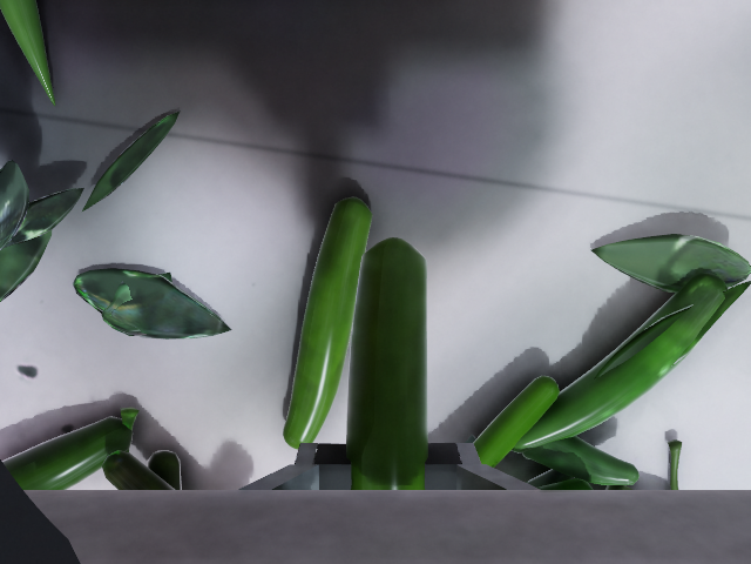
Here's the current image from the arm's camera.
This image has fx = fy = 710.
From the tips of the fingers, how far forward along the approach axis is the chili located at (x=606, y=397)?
10.2 cm
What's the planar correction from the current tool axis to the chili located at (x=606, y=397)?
Right: 9.5 cm, down: 1.5 cm
